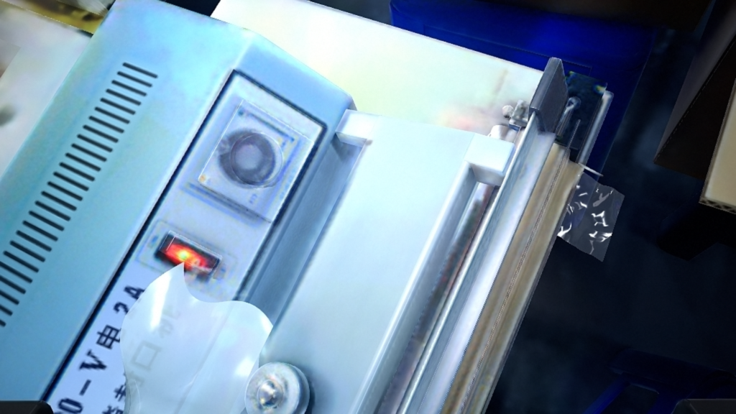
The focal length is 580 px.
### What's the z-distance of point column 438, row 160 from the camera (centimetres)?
30.4 centimetres

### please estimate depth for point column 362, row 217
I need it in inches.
12.3 inches

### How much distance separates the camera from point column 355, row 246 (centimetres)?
30.6 centimetres

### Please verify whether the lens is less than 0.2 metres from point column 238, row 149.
No

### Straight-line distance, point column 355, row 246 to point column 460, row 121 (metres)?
0.146 metres

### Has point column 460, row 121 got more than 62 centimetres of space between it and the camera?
No

